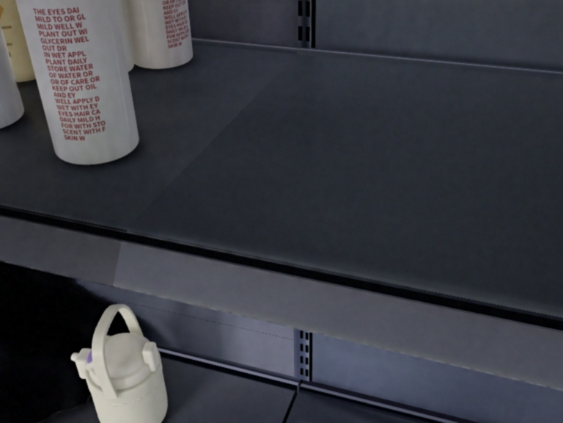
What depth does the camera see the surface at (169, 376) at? about 877 mm
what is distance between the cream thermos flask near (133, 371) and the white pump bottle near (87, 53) about 483 mm
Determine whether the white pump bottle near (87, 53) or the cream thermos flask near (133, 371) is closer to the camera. the white pump bottle
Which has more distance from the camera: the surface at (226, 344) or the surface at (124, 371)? the surface at (226, 344)
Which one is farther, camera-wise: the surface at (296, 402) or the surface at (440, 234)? the surface at (296, 402)
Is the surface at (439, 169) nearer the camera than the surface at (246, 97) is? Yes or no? yes
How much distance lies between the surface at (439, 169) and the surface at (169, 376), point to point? about 623 mm
